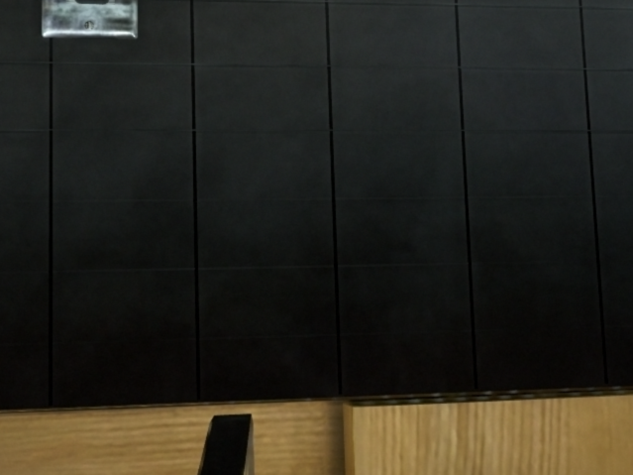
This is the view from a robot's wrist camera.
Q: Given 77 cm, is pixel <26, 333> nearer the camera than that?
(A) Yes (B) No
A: (A)
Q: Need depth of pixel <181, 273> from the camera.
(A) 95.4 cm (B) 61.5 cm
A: (B)
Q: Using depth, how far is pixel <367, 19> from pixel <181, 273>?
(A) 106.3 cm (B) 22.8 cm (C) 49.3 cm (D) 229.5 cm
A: (B)
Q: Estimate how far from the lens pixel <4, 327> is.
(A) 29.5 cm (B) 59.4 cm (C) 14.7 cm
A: (B)
